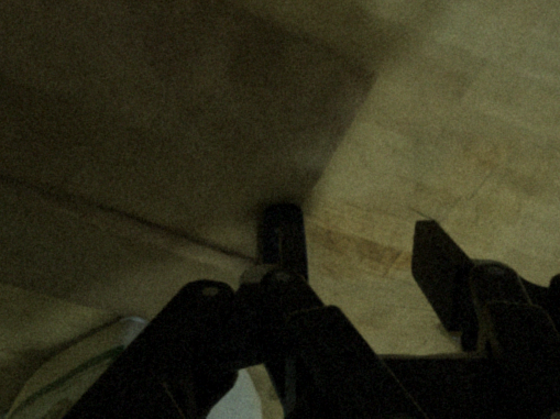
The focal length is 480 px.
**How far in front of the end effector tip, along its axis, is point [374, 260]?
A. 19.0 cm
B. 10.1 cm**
B. 10.1 cm

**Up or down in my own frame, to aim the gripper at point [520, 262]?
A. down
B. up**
A. down

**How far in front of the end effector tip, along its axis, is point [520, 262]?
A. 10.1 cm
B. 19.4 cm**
A. 10.1 cm

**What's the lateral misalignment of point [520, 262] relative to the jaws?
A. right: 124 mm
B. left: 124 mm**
A. right: 124 mm

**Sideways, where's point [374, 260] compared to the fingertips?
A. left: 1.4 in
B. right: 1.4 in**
B. right: 1.4 in

